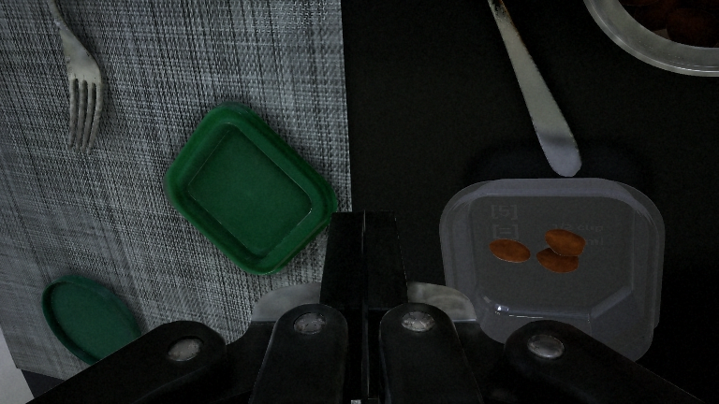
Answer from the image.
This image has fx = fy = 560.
> From the fingertips, how far forward (along the gripper axis) is the silver fork near <83, 67>?
20.6 cm
> How much space is there between your fingertips and the green round lid near <76, 314>?
38.2 cm
> I need the distance from the fingertips to the green square lid near <266, 215>.
19.6 cm
> how far left-right is the almond near <566, 242> relative to the hand
right by 9.5 cm
> Along the line the hand is pointing, how far ahead of the fingertips does the almond near <566, 242> lie?
11.0 cm
